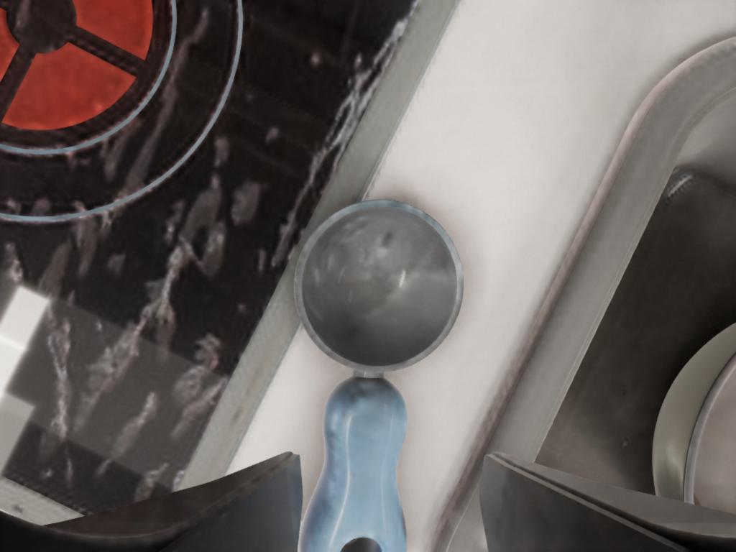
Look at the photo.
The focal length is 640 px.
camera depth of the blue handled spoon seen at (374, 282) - 6.0 inches.
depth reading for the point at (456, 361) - 6.0 inches.
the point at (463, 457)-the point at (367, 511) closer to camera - The point at (367, 511).
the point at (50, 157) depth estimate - 5.8 inches.
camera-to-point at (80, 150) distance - 5.8 inches.
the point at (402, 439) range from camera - 5.4 inches.
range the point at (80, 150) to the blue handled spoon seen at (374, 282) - 2.9 inches.
